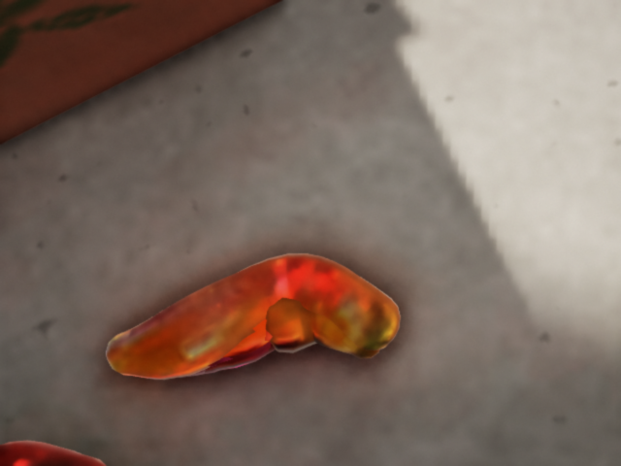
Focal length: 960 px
is the loose orange-red pepper at (x=220, y=335) thinner than 2 cm across
(Y/N) N
depth from camera for the loose orange-red pepper at (x=220, y=335)
Round it. About 32 cm.
Before I go further, how long is the loose orange-red pepper at (x=220, y=335)? Round it. About 9 cm.
